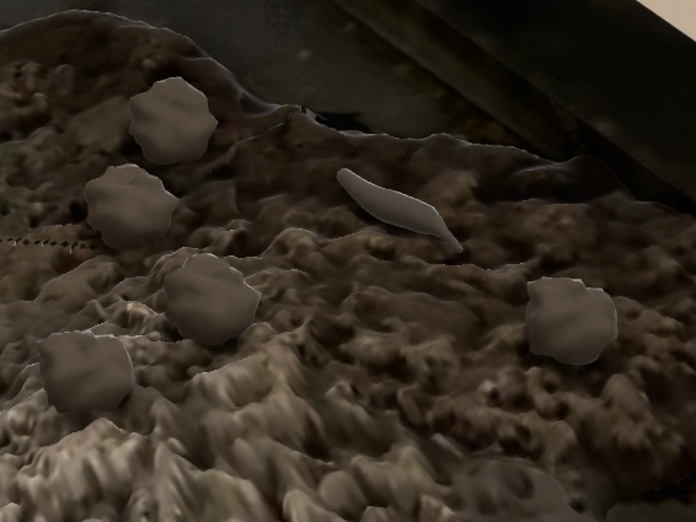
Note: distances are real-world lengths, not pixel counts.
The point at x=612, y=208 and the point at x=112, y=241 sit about 0.13 meters from each other.
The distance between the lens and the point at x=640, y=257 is 1.54 meters.
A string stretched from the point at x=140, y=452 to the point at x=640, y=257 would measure 0.16 meters.
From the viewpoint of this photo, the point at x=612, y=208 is 1.56 meters away.
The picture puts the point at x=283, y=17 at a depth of 1.64 meters.
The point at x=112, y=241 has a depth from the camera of 1.56 meters.
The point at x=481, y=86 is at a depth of 1.61 meters.
